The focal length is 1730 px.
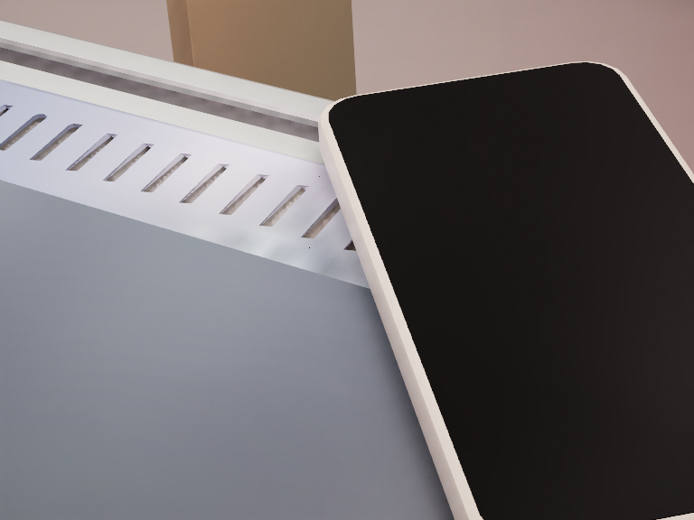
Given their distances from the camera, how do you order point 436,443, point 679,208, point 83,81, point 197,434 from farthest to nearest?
point 83,81 → point 679,208 → point 197,434 → point 436,443

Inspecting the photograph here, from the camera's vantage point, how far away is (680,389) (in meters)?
0.324

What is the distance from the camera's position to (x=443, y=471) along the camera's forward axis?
1.035ft

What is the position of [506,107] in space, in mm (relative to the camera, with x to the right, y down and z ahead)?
(38, -36, 410)

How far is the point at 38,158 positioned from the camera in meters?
0.429

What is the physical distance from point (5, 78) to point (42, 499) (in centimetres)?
17.0

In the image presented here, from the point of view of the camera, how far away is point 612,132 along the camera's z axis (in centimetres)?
39.8

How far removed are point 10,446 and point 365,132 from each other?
11.7 centimetres

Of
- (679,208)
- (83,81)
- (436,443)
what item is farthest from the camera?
(83,81)

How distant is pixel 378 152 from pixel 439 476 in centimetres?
10.1

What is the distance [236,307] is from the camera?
0.371m

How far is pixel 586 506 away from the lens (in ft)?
0.985

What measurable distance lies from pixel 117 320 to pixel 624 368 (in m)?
0.110

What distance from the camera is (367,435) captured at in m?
0.336

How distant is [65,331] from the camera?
1.207ft

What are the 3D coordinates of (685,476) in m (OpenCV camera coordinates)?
(0.060, 0.038, 0.305)

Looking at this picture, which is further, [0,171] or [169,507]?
[0,171]

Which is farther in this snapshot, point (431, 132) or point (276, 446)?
point (431, 132)

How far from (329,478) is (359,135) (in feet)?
0.342

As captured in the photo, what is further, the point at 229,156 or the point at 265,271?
the point at 229,156

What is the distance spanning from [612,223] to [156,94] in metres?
0.149

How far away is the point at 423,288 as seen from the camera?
0.354m

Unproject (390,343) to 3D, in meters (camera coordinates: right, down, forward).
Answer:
(0.009, 0.017, 0.353)
